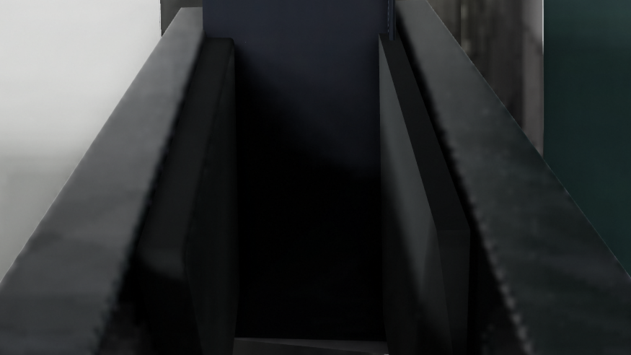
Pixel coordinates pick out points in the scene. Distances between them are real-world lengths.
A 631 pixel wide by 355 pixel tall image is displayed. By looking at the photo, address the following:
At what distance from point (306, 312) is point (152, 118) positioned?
2.7 cm

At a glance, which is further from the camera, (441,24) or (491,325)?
(441,24)

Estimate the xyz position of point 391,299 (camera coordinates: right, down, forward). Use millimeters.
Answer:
(7, 11, 53)

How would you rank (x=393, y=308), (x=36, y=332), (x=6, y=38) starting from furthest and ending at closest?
(x=6, y=38), (x=393, y=308), (x=36, y=332)

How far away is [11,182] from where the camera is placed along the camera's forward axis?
0.249ft

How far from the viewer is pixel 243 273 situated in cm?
6.1

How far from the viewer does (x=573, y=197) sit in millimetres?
157

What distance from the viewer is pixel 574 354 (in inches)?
1.08

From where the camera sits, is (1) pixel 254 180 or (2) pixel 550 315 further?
(1) pixel 254 180

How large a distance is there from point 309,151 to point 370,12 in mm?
16

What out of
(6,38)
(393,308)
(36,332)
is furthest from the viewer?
(6,38)

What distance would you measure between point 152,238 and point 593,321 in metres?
0.025

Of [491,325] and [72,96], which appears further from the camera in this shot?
[72,96]

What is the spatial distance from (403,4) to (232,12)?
0.064ft

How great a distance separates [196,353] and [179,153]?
0.048 ft

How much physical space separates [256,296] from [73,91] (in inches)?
1.52

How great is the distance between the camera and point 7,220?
0.076 metres

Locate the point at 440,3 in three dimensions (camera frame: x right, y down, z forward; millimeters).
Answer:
(34, -47, 156)

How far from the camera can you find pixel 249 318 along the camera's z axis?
6.1cm

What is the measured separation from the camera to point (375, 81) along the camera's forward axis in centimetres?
5.9

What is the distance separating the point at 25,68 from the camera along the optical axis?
7.5 centimetres

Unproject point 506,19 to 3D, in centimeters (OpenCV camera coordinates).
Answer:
(3.0, -2.5, 9.2)

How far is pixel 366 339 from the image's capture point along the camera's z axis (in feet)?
0.197
